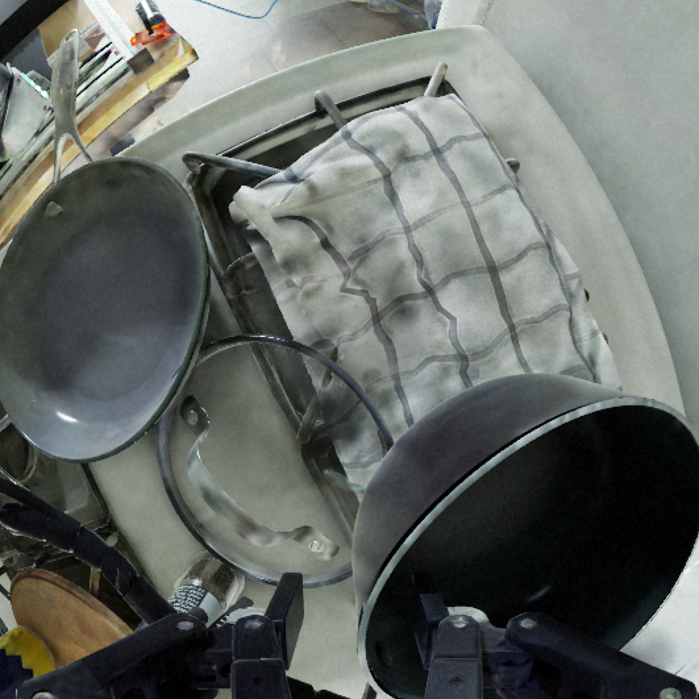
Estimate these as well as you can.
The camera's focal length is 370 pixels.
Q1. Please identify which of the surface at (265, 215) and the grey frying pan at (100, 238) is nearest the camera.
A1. the surface at (265, 215)

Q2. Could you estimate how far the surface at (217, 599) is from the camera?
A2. 0.186 m

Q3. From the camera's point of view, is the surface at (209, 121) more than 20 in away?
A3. no

